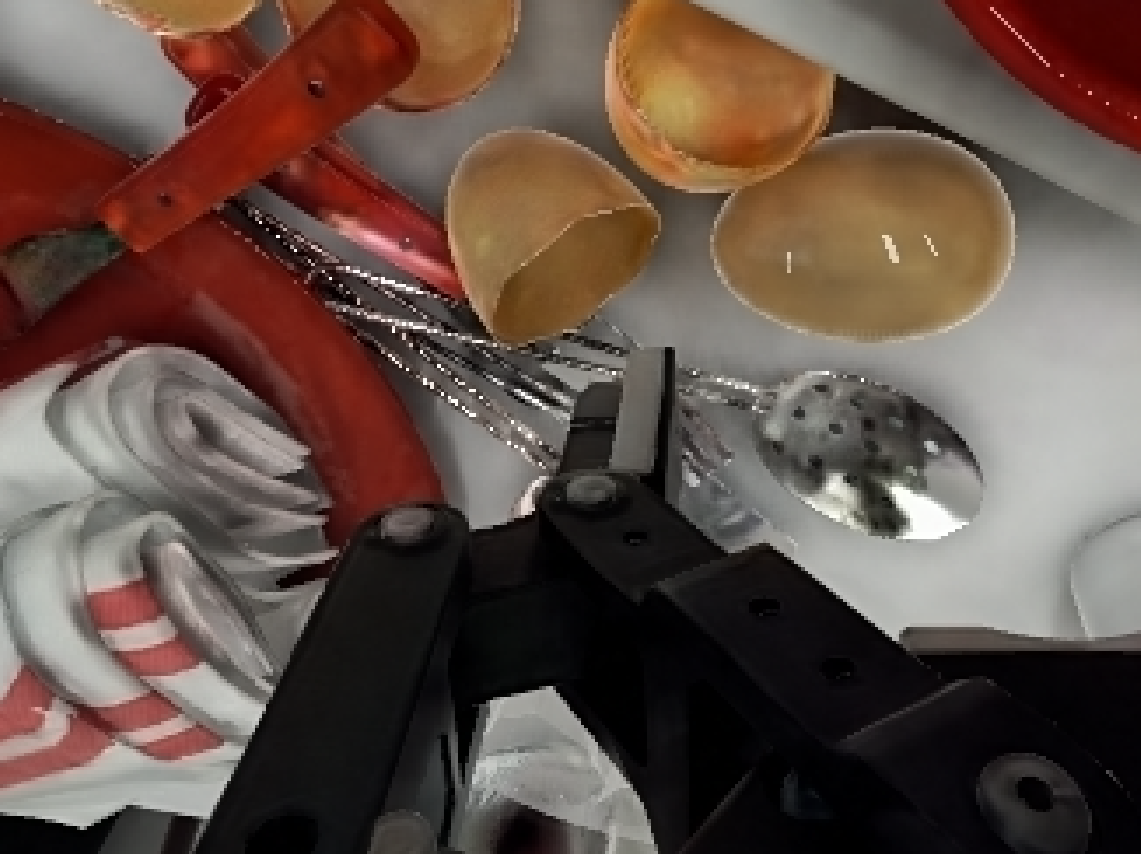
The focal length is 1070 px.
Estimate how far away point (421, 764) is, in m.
0.09
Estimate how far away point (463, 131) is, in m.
0.24
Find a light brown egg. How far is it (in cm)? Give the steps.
Pixel: (848, 211)
Opposite edges: (711, 236), (1014, 236)
Apparent span = 1014 - 711 = 303 px
Physical span ~ 6.1 cm
Depth = focal length * physical span / apparent span = 1070 * 6.1 / 303 = 21.5 cm
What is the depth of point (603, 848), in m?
0.35
